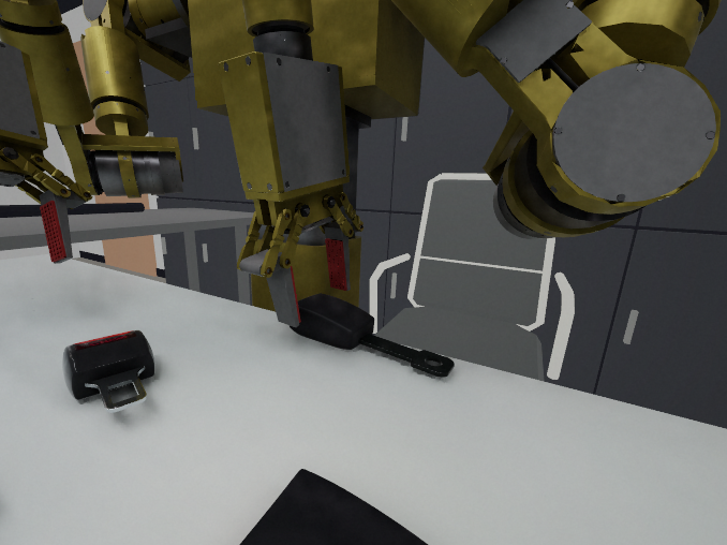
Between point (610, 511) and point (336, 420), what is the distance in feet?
0.47

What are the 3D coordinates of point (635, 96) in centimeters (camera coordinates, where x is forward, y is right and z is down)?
(16.9, 13.5, -8.8)

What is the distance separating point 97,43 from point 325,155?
1.755 ft

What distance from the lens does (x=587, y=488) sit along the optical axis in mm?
169

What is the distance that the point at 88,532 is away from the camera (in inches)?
5.12

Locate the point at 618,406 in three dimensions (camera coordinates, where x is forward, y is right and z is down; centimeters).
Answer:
(23.9, 18.0, 9.5)

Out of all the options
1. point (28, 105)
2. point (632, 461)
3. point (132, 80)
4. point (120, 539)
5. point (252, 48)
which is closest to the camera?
point (120, 539)

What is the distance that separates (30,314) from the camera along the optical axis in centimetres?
33.5

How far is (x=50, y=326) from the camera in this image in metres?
0.31

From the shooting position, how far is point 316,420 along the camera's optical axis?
20.5 cm

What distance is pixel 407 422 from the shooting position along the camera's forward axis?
0.21 metres

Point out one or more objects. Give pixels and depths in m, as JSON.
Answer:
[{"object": "black seat belt extender", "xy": [108, 352], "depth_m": 0.218}, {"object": "black seat belt buckle", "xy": [316, 313], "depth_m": 0.300}]

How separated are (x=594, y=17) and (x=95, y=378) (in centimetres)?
39.9

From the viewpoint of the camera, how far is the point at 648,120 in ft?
0.55

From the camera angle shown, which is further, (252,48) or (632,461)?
(252,48)

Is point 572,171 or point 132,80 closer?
point 572,171

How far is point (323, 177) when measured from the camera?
27.1cm

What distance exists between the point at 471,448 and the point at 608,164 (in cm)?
17.0
